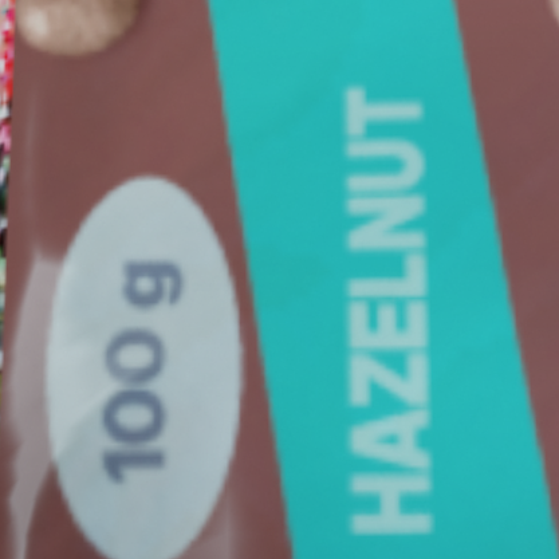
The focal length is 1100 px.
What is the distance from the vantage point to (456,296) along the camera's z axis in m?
0.108

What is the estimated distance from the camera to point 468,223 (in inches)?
4.26

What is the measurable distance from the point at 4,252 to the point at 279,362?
3.0 centimetres

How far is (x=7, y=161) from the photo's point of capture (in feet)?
0.371

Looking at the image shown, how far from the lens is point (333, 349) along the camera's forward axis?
107mm

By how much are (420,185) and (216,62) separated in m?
0.025

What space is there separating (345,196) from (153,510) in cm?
3.6

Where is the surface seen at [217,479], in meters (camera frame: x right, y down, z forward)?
(-0.006, 0.019, 0.107)

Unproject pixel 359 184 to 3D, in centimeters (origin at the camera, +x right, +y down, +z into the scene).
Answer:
(0.8, -0.9, 11.0)

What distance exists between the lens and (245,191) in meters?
0.110

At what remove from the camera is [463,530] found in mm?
105

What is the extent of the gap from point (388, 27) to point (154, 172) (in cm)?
2.8

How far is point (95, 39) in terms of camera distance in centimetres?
11.4

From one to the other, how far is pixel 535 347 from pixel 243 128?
0.119 ft

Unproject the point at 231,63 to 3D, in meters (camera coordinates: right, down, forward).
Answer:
(-0.005, -0.022, 0.113)

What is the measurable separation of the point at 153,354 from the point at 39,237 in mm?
16

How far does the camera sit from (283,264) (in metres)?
0.109

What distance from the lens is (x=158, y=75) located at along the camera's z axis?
0.374 ft
